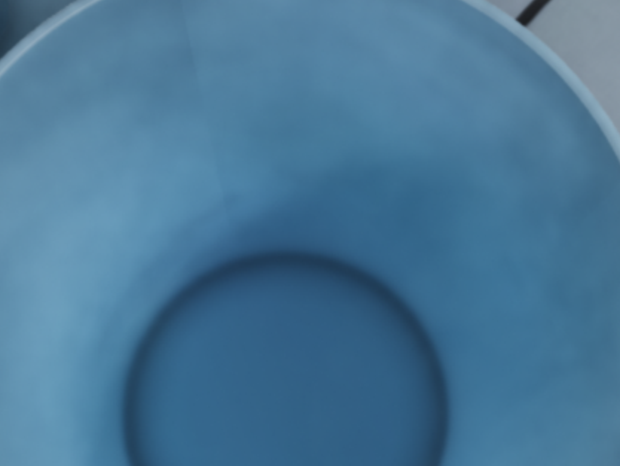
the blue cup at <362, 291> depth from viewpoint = 7.7 in.
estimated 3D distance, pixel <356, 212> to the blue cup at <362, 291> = 0.8 in.
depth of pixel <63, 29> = 4.8 in.
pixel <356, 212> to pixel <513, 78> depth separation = 2.0 in.
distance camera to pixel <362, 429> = 7.4 in.
